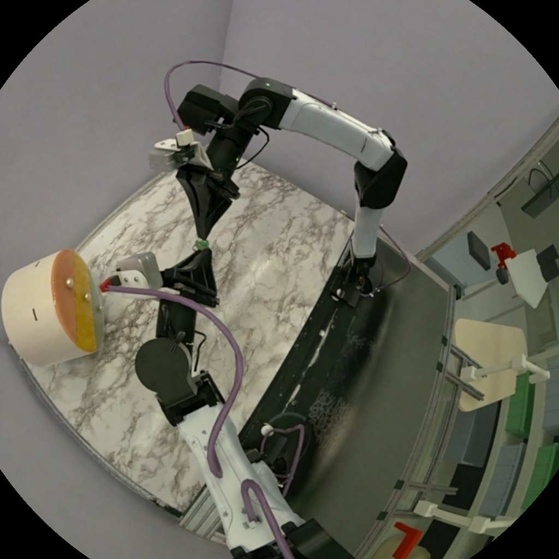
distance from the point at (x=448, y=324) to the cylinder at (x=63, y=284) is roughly 121.7 cm
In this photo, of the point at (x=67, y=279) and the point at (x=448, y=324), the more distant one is the point at (x=448, y=324).
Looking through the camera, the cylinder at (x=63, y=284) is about 31.0 cm away.
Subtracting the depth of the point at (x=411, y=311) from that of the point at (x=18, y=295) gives -50.3 cm.
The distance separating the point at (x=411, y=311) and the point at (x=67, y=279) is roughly 99.4 cm.
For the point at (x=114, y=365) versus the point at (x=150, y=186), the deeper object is the point at (x=150, y=186).
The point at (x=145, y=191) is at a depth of 72.1 cm.
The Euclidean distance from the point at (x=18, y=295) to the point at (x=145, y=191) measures 59.6 cm.
